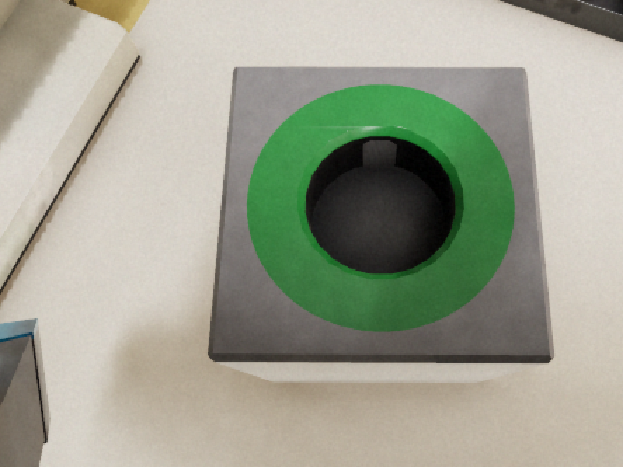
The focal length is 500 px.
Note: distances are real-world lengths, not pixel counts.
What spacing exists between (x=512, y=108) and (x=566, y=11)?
0.389 feet

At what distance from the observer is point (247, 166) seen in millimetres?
114

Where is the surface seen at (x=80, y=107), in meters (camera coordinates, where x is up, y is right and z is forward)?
(0.044, -0.080, 0.191)

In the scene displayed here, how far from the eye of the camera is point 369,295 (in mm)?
101

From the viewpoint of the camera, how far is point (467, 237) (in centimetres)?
10.3

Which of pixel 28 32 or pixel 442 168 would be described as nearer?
pixel 442 168

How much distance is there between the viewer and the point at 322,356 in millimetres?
98

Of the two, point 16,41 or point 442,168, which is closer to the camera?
point 442,168

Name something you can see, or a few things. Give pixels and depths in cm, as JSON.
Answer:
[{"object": "cube", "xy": [361, 254], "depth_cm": 12.0}]

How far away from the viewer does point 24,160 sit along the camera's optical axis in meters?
0.181

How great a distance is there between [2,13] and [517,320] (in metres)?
0.202

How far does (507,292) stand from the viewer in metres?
0.098

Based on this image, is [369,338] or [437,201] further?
[437,201]

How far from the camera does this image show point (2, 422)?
0.227 ft

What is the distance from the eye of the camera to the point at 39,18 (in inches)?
7.80

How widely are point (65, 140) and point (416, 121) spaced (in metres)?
0.133

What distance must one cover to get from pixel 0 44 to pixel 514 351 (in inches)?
7.89

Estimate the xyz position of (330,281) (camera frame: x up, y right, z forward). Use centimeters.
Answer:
(-1.0, 0.4, 10.3)
